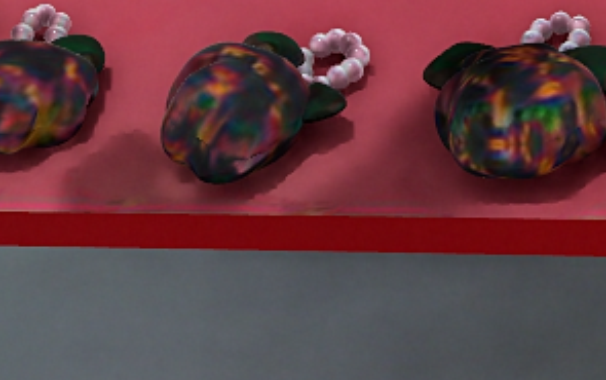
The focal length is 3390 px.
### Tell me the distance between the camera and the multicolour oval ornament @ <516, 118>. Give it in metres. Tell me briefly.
Roughly 1.2 m.

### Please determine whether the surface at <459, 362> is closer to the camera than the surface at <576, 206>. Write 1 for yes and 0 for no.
0

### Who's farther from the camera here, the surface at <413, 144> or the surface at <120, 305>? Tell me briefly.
The surface at <120, 305>, by depth.

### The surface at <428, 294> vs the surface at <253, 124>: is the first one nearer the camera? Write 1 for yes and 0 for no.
0

